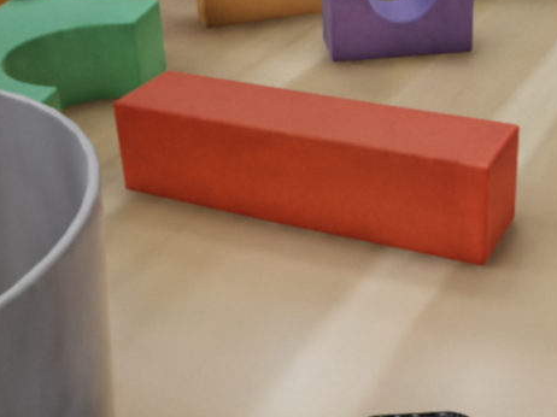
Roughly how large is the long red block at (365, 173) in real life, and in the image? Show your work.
Physical size ≈ 15.3 cm
Edges: (118, 135), (515, 197)
Size in the image = √((515 - 118)² + (197 - 135)²) = 402 px
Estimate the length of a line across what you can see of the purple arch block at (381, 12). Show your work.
Physical size ≈ 8.0 cm
Edges: (321, 16), (473, 7)
Size in the image = √((473 - 321)² + (16 - 7)²) = 152 px
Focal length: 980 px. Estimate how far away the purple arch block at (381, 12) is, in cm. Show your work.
Distance from the camera = focal length · physical size / size in the image = 980 · 8.0 / 152 = 51.6 cm
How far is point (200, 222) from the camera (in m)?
0.366
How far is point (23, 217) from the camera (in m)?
0.176
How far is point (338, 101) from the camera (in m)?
0.369
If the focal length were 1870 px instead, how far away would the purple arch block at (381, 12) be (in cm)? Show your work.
Distance from the camera = focal length · physical size / size in the image = 1870 · 8.0 / 152 = 98.4 cm
